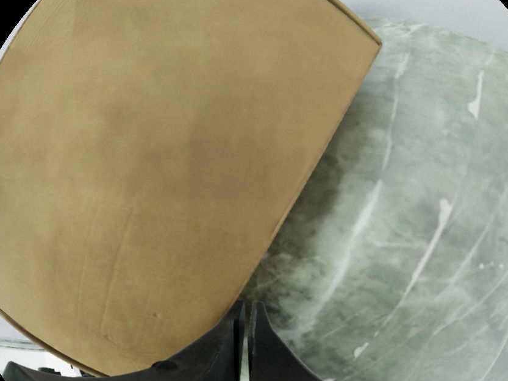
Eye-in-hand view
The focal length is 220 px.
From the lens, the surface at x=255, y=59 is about 70 millimetres away.
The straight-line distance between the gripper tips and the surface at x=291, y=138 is 86 millimetres.
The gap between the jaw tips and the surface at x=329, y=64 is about 124 millimetres.
